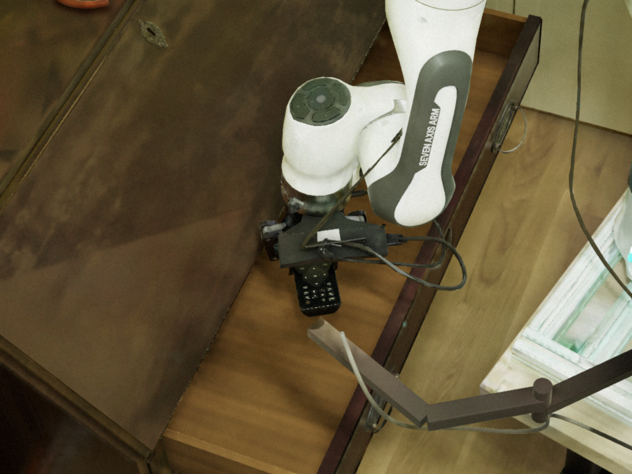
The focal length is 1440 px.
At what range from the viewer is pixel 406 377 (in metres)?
2.789

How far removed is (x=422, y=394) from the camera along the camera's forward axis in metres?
2.762

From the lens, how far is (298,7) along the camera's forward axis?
2119mm

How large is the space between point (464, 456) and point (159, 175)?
3.407 ft

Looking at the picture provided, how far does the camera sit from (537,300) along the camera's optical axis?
2.875 metres

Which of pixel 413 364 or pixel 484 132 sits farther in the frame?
pixel 413 364

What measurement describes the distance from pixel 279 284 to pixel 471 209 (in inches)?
12.36

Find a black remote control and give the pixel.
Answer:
(312, 290)

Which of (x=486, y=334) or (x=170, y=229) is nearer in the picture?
(x=170, y=229)

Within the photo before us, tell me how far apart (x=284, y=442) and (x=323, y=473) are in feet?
0.469

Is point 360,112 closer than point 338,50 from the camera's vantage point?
Yes

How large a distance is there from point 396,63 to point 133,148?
0.614 metres

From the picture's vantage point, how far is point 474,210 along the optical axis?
3025 mm

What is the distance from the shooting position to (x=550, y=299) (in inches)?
74.19

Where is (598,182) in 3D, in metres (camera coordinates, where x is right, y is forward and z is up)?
(0.600, 3.046, 0.115)

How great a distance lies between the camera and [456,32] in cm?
151.4

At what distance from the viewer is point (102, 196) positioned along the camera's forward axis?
1836 mm

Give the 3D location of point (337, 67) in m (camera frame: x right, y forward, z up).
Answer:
(0.033, 2.139, 0.252)
